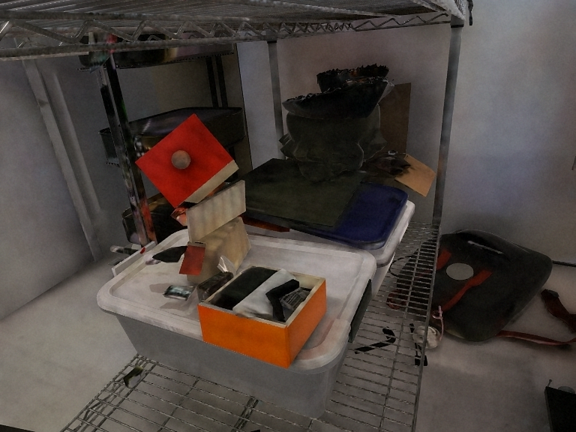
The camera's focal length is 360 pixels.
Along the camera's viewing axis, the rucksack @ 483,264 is 965 millimeters out.
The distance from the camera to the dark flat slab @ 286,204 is 798 millimeters.
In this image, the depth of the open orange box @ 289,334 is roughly 448 millimeters.
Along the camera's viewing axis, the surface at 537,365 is 791 millimeters out.
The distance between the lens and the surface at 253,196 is 827 millimeters.
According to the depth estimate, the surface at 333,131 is 807 millimeters from the camera.
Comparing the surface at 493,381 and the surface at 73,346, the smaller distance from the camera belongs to the surface at 493,381.
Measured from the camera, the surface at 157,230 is 1127 millimeters away.
